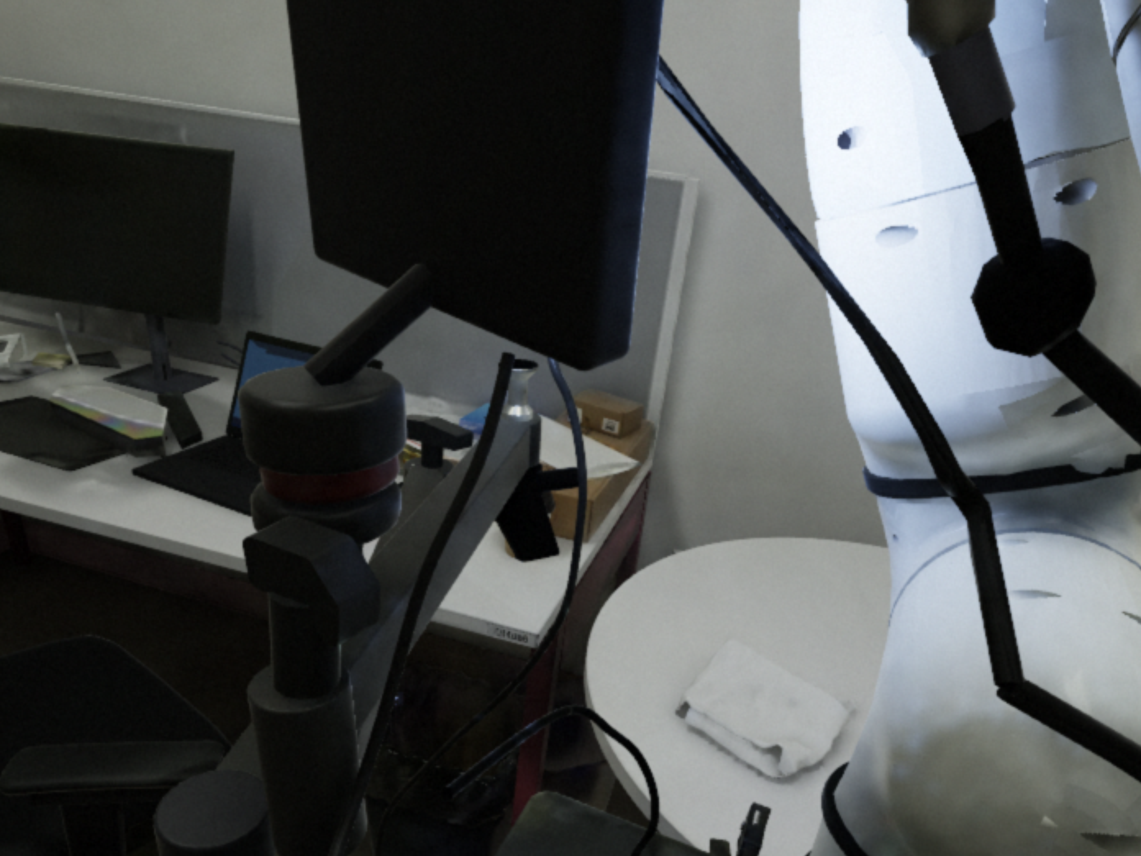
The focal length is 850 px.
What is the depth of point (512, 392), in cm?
46.4
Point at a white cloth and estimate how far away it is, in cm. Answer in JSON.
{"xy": [764, 723], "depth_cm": 102.3}
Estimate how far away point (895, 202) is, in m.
0.277
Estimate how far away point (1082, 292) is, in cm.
17.2
